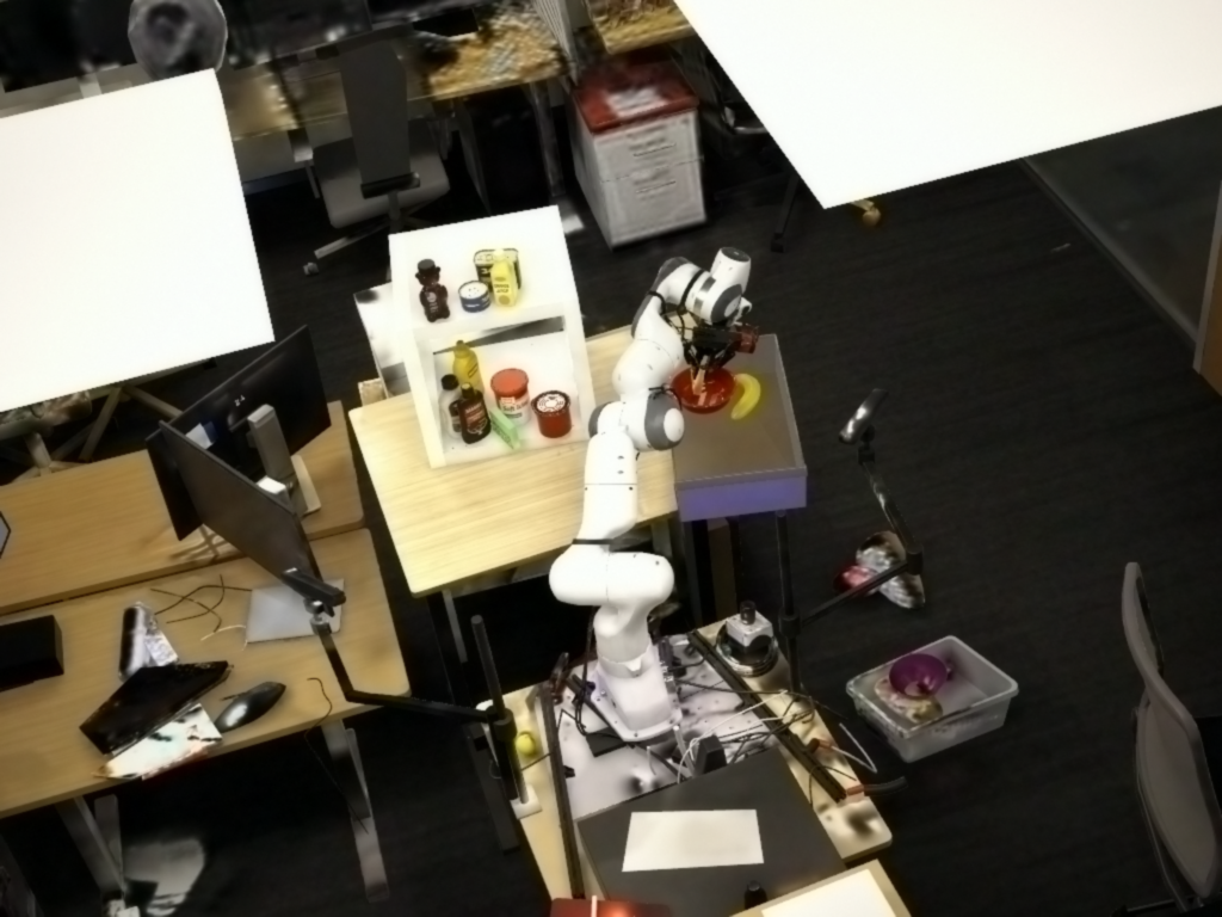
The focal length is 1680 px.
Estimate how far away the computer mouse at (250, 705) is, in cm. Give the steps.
Physical span ≈ 17.7 cm
Opposite edges: (217, 728), (283, 684)
Span in the image = √((283 - 217)² + (728 - 684)²) = 79 px
Distance from the camera = focal length · physical span / span in the image = 1680 · 17.7 / 79 = 376.4 cm
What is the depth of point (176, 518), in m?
4.135
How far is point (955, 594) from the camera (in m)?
4.879
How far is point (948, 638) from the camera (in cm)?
455.3
